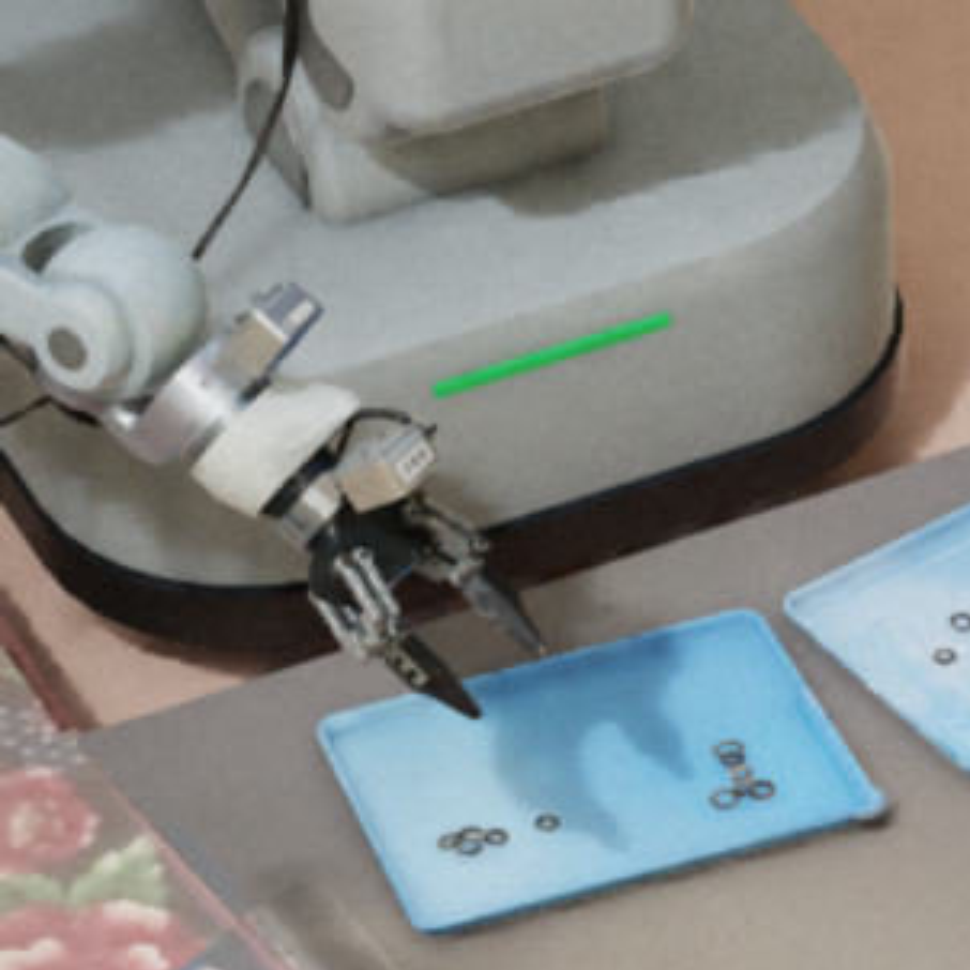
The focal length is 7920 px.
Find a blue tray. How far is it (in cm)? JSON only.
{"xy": [419, 766], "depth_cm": 465.3}
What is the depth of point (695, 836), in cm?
460.6
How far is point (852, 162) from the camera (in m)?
5.00
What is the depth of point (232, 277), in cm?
486.6
